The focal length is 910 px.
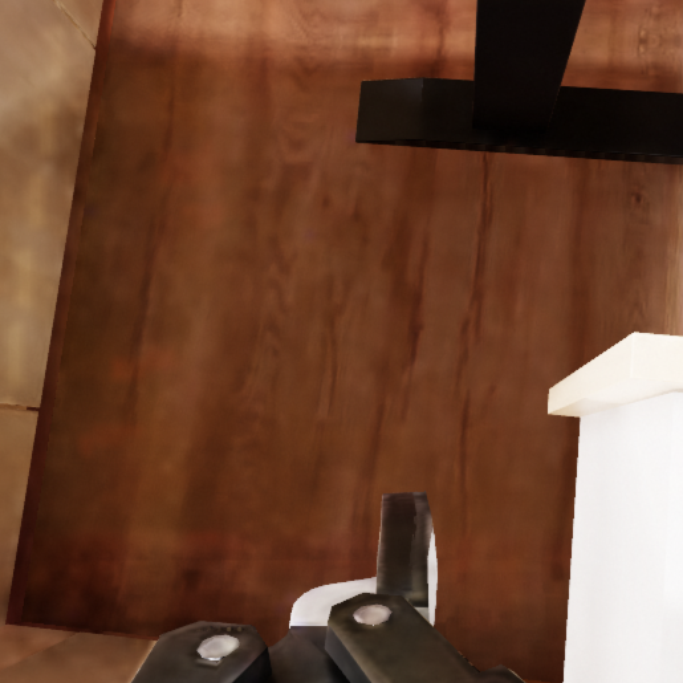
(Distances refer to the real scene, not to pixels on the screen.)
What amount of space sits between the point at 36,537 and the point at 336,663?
3.421 feet

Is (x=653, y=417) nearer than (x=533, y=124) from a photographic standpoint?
Yes

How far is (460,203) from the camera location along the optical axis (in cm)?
106.5

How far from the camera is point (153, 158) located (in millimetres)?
1118

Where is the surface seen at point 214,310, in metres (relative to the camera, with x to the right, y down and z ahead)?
(-0.149, -0.036, 1.085)

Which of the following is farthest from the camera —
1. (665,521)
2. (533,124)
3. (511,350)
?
(511,350)

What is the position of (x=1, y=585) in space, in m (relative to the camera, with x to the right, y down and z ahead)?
(-0.340, 0.245, 0.952)

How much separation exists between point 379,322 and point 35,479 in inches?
16.93

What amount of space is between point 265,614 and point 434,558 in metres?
0.941

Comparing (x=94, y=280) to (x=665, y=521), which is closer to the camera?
(x=665, y=521)

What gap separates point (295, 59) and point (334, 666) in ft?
3.512

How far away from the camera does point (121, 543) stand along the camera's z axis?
106.6 cm

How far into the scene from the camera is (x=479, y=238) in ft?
3.468

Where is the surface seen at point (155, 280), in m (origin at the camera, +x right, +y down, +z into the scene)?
(-0.220, -0.073, 1.099)

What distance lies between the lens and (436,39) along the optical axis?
43.03 inches

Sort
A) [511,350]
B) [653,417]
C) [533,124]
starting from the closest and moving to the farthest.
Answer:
[653,417] → [533,124] → [511,350]

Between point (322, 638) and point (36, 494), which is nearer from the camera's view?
point (322, 638)

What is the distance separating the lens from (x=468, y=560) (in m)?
1.015

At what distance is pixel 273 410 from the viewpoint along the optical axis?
1.062 meters

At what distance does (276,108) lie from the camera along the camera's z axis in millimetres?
1107

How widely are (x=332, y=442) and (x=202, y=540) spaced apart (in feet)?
0.602

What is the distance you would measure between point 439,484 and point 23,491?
44.3 cm

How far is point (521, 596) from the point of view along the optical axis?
1.003 m
